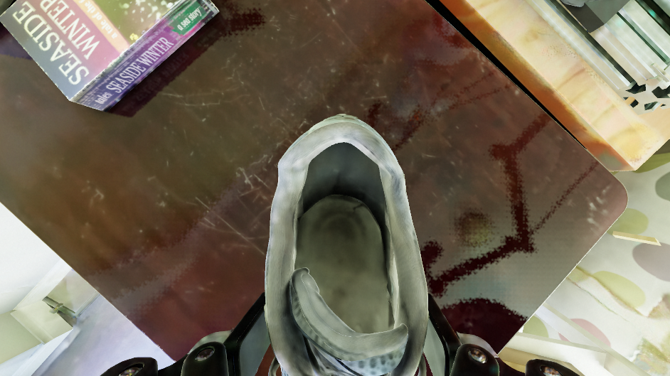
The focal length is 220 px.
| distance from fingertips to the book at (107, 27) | 33.4cm |
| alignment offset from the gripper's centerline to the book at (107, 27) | 23.6cm left, then 21.9cm up |
